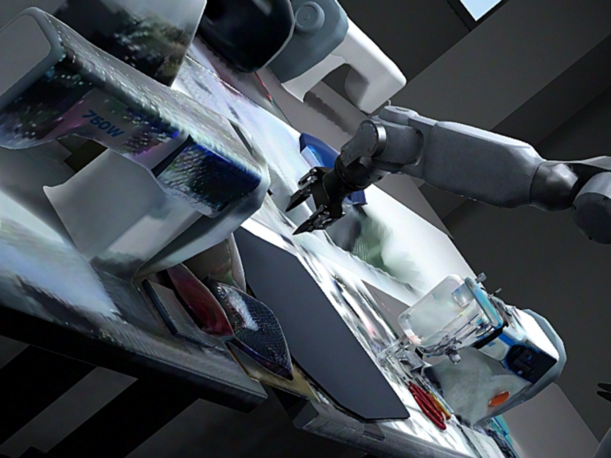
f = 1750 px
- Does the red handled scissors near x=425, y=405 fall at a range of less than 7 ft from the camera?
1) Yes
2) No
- 2)
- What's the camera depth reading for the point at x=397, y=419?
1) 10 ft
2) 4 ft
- 1)
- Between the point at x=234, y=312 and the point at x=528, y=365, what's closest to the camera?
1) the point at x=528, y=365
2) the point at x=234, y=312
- 2)
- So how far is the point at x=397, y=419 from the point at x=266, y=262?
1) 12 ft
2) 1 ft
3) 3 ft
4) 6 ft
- 2)
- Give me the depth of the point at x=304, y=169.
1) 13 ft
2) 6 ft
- 1)
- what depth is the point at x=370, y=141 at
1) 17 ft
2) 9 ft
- 2)
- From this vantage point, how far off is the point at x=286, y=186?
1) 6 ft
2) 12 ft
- 2)
